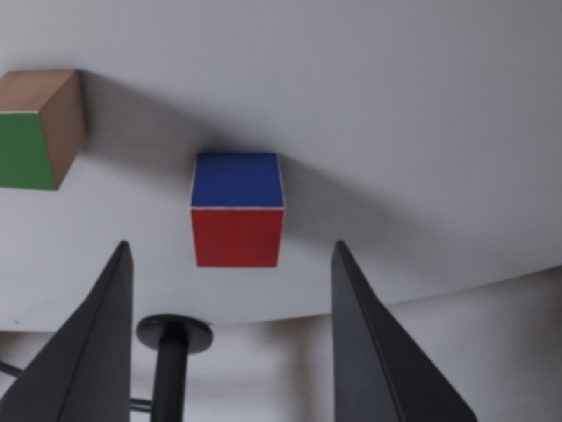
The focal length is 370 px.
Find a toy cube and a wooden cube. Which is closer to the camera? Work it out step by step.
Toy cube: at (238, 198), depth ≈ 15.5 cm
Wooden cube: at (26, 153), depth ≈ 12.9 cm
Comparison: 12.9 < 15.5
Closer: wooden cube
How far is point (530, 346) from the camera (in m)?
0.316
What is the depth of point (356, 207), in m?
0.207
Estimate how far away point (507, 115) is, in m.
0.157
